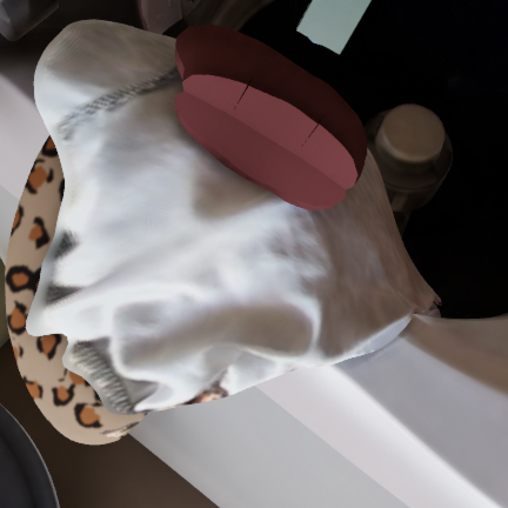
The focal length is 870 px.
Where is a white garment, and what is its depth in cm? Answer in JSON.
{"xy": [141, 321], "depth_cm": 46.6}
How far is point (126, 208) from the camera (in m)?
0.47
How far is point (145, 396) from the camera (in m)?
0.47
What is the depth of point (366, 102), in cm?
131.3
